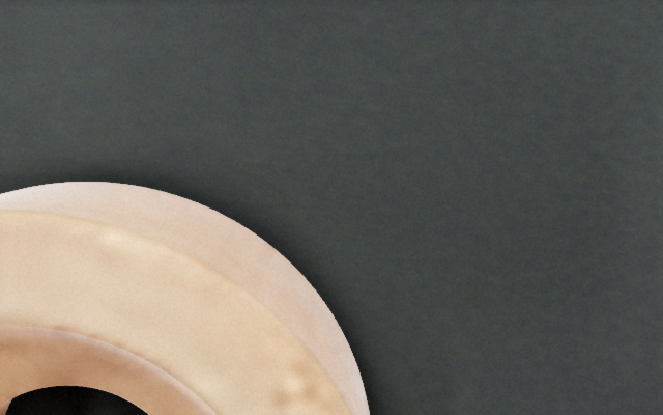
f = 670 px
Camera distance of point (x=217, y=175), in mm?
It's roughly 96mm from the lens.
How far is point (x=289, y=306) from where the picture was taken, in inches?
3.0in, roughly.
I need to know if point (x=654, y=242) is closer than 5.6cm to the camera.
no
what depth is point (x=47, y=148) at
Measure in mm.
95mm.
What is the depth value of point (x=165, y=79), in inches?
Its depth is about 3.7in.
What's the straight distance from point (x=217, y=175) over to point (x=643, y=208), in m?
Straight line: 0.063m.
